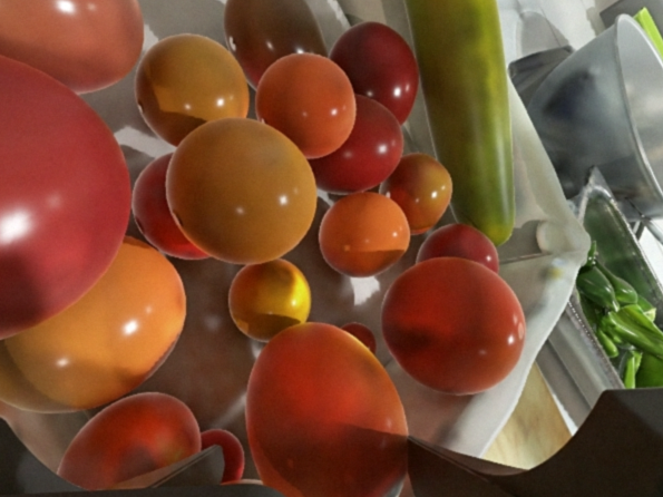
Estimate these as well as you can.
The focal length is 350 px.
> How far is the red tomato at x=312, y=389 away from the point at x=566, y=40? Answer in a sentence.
It's about 1003 millimeters.
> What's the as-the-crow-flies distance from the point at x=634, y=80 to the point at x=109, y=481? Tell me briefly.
Looks like 1069 millimeters.
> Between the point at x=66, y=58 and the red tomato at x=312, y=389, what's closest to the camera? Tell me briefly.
The point at x=66, y=58, it seems.
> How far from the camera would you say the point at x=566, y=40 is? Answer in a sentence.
It's 810 millimeters away.
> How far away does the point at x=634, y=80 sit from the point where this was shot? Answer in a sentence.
The camera is 779 millimeters from the point at x=634, y=80.
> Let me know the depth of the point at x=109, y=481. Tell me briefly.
Approximately 124 millimeters.
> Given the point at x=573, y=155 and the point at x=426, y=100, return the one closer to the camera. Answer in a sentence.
The point at x=426, y=100 is closest.
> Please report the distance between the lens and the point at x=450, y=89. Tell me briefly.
Depth: 277 millimeters.
